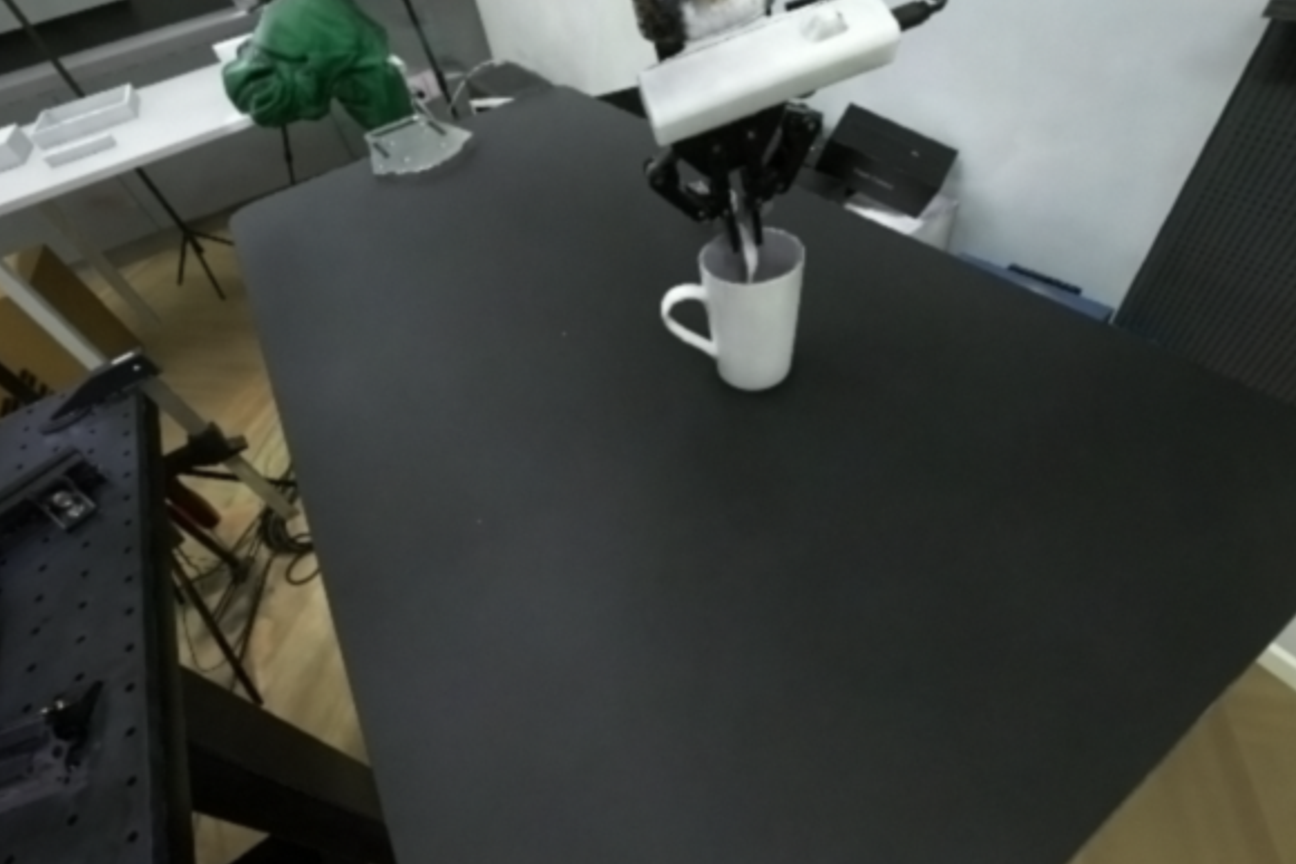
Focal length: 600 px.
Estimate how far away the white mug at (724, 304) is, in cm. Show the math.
True size ≈ 11.3 cm
Edges: (663, 297), (797, 313)
Size in pixels = √((797 - 663)² + (313 - 297)²) = 135 px
Depth = focal length · true size / size in pixels = 600 · 11.3 / 135 = 50.2 cm
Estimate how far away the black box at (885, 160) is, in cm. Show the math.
True size ≈ 20.0 cm
Edges: (831, 135), (941, 187)
Size in pixels = √((941 - 831)² + (187 - 135)²) = 122 px
Depth = focal length · true size / size in pixels = 600 · 20.0 / 122 = 98.4 cm
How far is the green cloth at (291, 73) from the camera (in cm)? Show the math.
True size ≈ 46.1 cm
Edges: (228, 97), (388, 37)
Size in pixels = √((388 - 228)² + (97 - 37)²) = 171 px
Depth = focal length · true size / size in pixels = 600 · 46.1 / 171 = 161.8 cm
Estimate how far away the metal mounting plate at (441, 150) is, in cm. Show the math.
True size ≈ 17.6 cm
Edges: (373, 162), (466, 131)
Size in pixels = √((466 - 373)² + (162 - 131)²) = 98 px
Depth = focal length · true size / size in pixels = 600 · 17.6 / 98 = 107.8 cm
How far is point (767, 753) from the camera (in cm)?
35.9
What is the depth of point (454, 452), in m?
0.574
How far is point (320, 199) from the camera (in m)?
1.049
